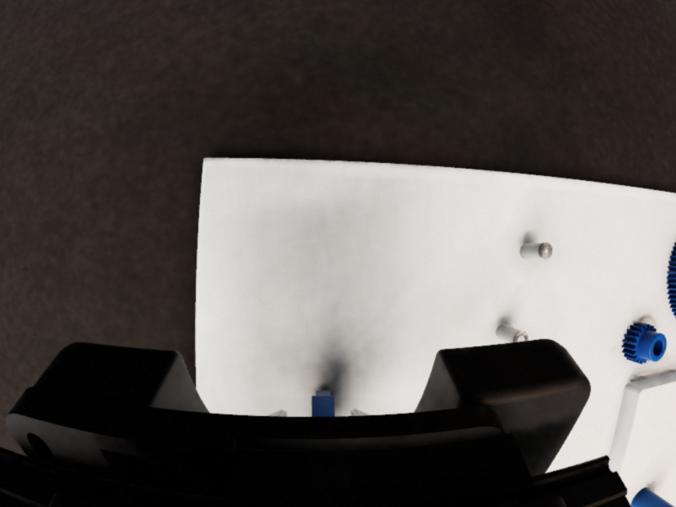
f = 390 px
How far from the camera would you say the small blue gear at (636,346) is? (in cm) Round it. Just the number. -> 17
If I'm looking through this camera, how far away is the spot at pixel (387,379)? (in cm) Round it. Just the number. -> 17
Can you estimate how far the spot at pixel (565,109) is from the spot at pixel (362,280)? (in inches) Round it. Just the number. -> 6
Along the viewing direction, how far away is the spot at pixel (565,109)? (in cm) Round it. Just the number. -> 18
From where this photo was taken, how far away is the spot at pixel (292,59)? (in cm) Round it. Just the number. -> 18
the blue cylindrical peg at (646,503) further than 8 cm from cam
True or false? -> true
